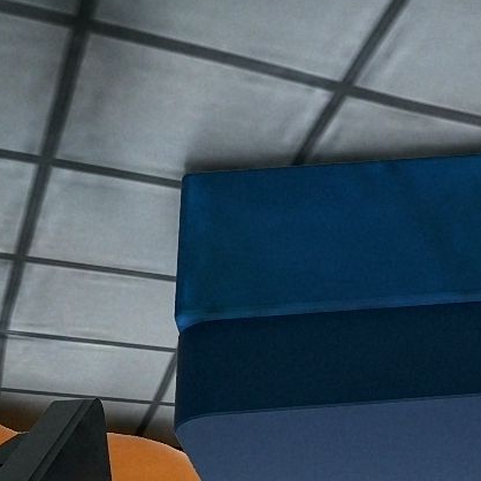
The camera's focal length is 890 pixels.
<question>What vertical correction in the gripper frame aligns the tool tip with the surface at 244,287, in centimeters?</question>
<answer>up: 2 cm</answer>
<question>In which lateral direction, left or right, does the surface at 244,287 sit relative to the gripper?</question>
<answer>left</answer>
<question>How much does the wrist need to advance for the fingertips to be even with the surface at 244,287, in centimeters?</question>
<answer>approx. 1 cm</answer>
